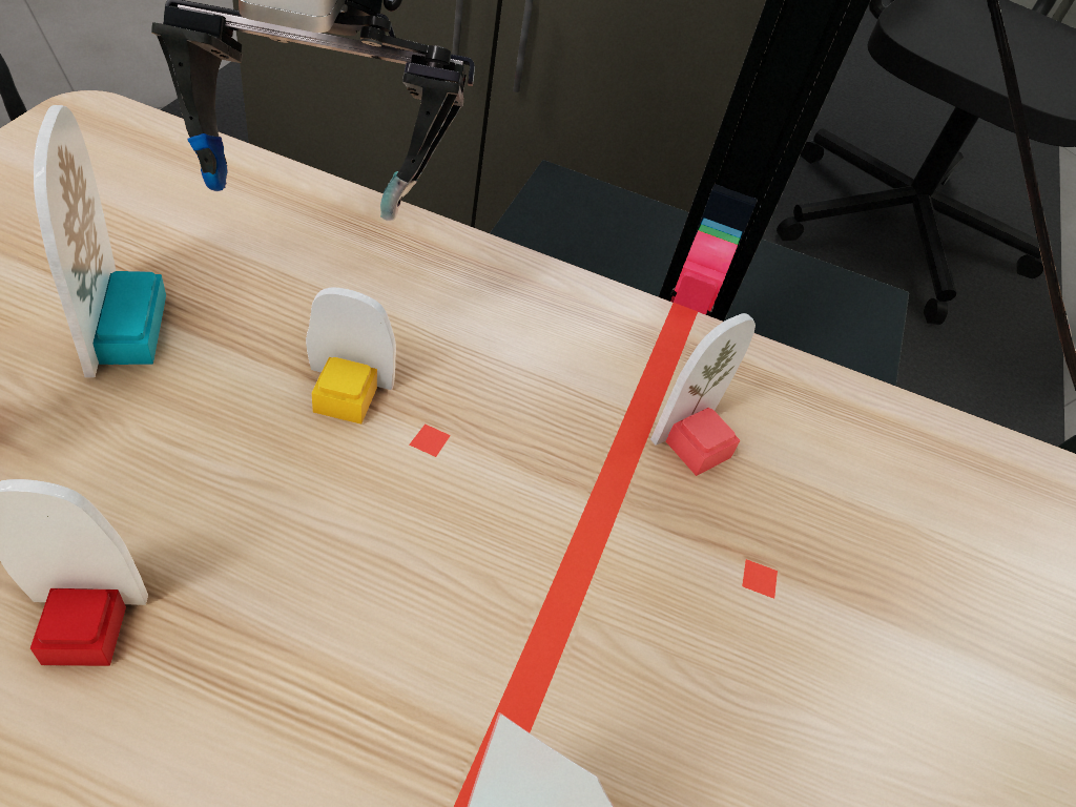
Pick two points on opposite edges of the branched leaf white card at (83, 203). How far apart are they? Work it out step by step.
True size ≈ 15.7 cm
Opposite edges: (52, 105), (135, 364)
Apparent size = √((135 − 52)² + (364 − 105)²) = 272 px
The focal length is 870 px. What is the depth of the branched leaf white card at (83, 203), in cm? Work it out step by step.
Distance from the camera = focal length × true size / apparent size = 870 × 15.7 / 272 = 50.2 cm
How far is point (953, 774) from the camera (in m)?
0.456
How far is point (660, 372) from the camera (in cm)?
61.4
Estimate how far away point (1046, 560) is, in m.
0.558
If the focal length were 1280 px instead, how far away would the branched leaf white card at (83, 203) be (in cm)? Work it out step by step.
Distance from the camera = focal length × true size / apparent size = 1280 × 15.7 / 272 = 73.9 cm
